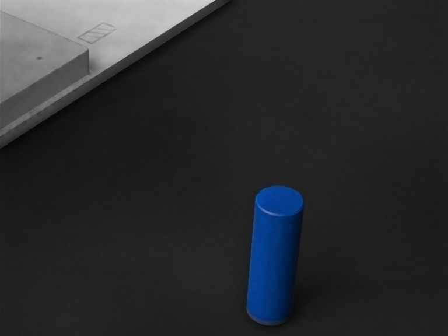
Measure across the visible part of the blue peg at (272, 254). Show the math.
Real size ≈ 1.6 cm
Opposite edges: (250, 253), (298, 257)
Size in pixels = √((298 - 250)² + (257 - 253)²) = 48 px
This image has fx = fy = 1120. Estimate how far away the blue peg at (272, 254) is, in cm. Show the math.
Distance = focal length × real size / size in pixels = 1120 × 1.6 / 48 = 37.3 cm
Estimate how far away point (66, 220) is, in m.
0.430
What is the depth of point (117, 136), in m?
0.477
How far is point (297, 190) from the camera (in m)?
0.453
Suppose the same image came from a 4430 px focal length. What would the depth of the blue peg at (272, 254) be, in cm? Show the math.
Distance = focal length × real size / size in pixels = 4430 × 1.6 / 48 = 147.7 cm
